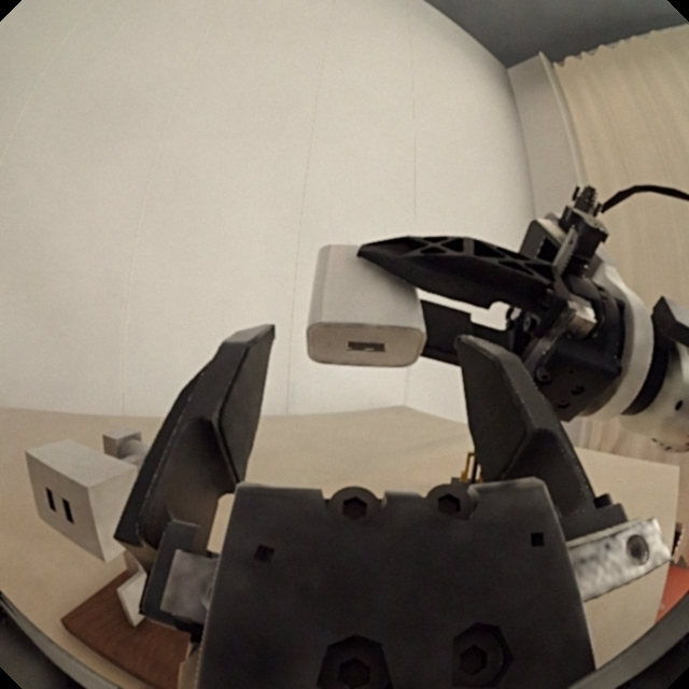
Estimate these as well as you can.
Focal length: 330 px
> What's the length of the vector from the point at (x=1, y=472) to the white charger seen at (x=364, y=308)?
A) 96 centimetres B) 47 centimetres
B
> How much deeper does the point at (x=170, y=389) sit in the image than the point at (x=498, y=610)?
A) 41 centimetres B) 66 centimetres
B
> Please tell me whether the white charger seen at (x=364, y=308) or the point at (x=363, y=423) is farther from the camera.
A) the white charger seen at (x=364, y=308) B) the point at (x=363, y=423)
B
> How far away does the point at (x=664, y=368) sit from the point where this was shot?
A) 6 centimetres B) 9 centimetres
B
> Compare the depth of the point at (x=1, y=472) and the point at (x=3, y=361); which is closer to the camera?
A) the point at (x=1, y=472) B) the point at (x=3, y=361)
A
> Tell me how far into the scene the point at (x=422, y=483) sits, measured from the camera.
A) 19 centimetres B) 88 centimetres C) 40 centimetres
C
